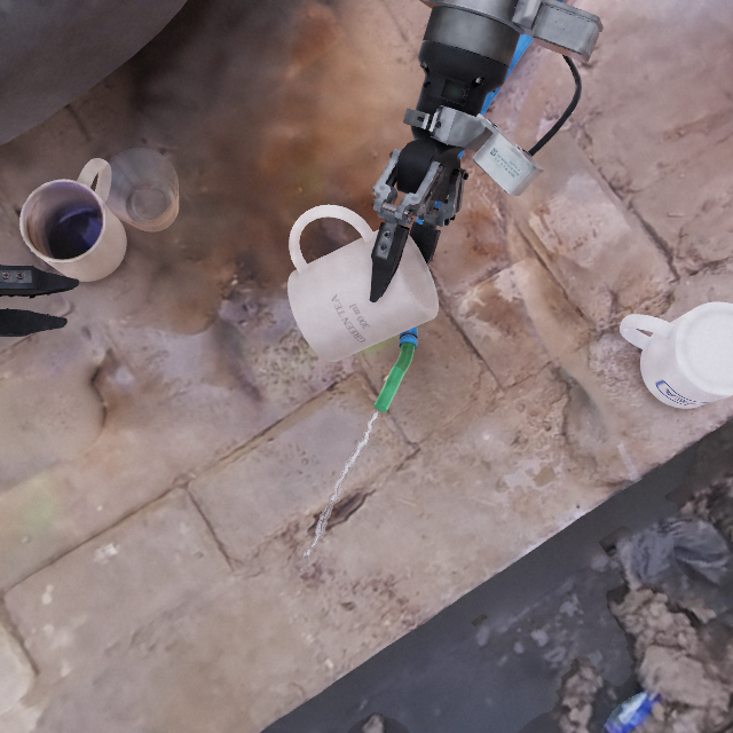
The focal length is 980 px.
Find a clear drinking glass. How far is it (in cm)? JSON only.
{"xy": [146, 204], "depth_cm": 102.3}
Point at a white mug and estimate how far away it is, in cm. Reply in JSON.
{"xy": [313, 298], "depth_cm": 76.8}
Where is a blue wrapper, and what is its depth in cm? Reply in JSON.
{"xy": [616, 723], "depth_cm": 129.2}
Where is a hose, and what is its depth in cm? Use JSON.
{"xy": [386, 393], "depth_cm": 92.6}
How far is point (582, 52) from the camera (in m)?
0.70
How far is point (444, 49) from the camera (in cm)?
71.5
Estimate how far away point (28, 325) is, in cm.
82.7
